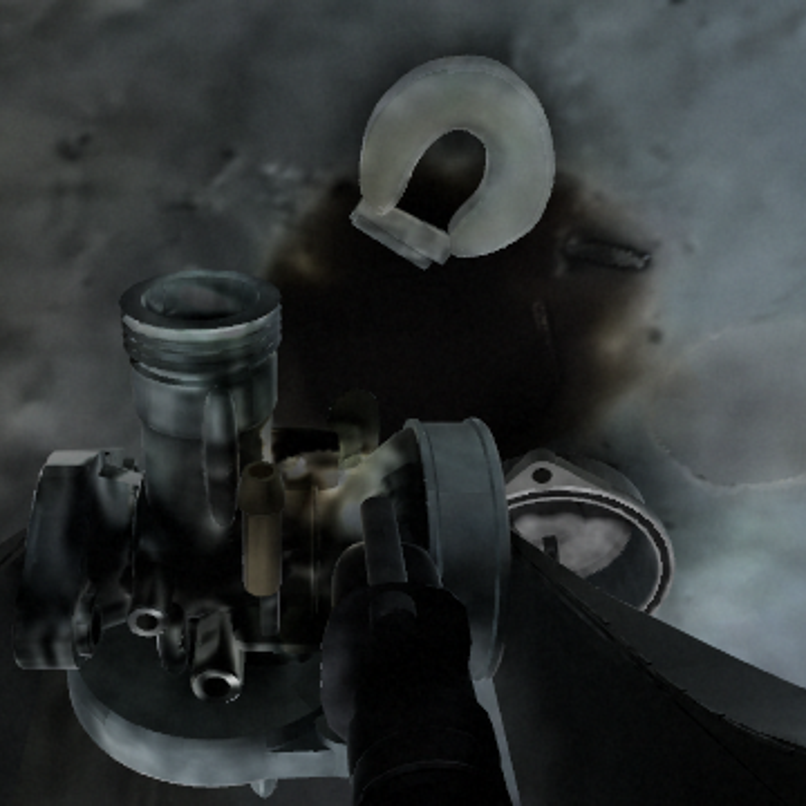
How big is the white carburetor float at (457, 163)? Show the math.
Real span ≈ 4.3 cm
Edges: (440, 263), (476, 56)
Apparent span = √((476 − 440)² + (263 − 56)²) = 210 px
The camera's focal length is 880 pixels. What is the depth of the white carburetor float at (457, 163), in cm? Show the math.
Distance = focal length × real span ÷ apparent span = 880 × 4.3 ÷ 210 = 18.0 cm
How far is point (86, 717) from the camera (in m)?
0.146
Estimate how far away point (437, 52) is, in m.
0.166
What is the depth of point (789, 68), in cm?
15.9
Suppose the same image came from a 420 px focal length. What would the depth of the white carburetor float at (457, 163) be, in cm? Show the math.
Distance = focal length × real span ÷ apparent span = 420 × 4.3 ÷ 210 = 8.6 cm
